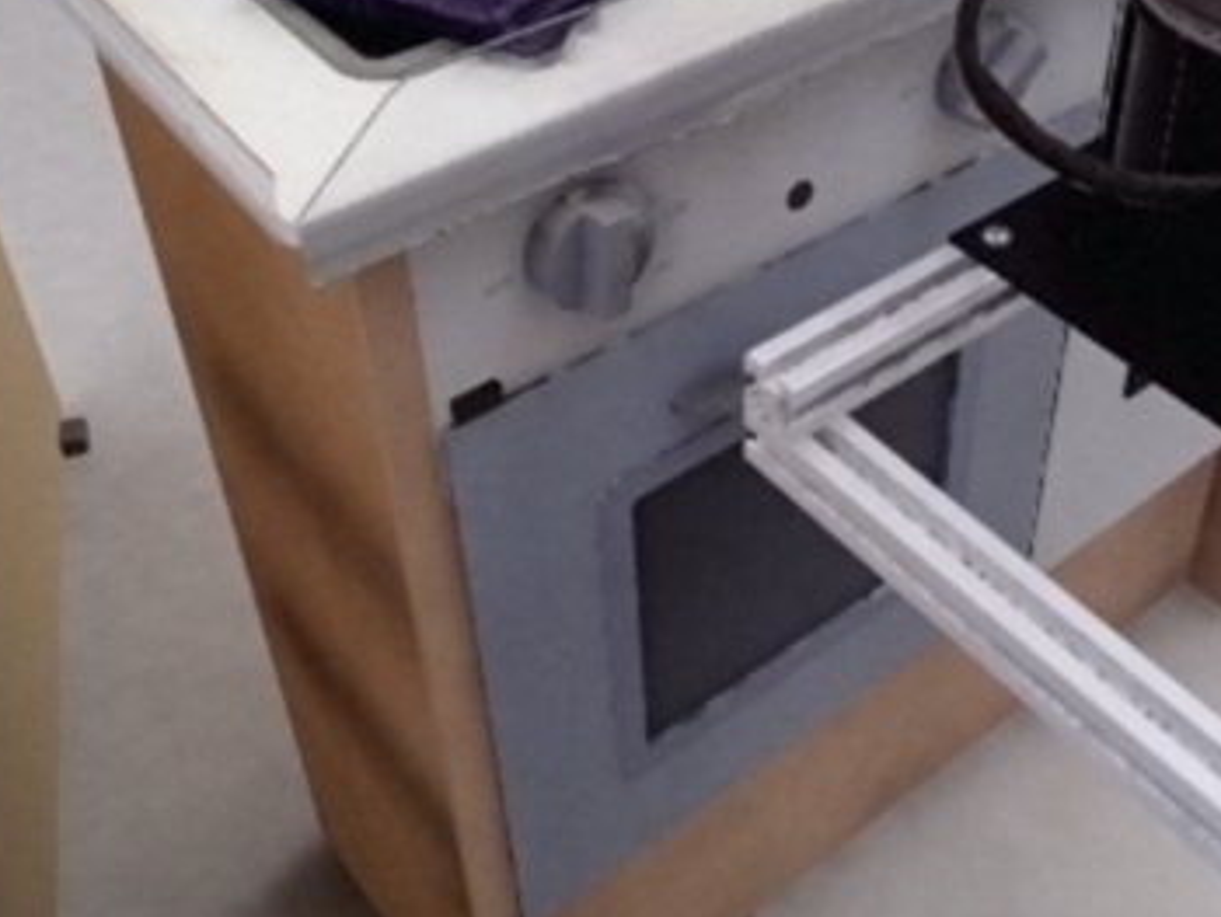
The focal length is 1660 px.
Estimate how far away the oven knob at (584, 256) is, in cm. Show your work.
Physical size ≈ 4.7 cm
Edges: (563, 309), (616, 177)
Size in the image = √((616 - 563)² + (309 - 177)²) = 142 px
Depth = focal length · physical size / size in the image = 1660 · 4.7 / 142 = 54.9 cm
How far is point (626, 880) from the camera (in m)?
0.904
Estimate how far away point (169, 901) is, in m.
1.030
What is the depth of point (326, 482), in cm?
69.6
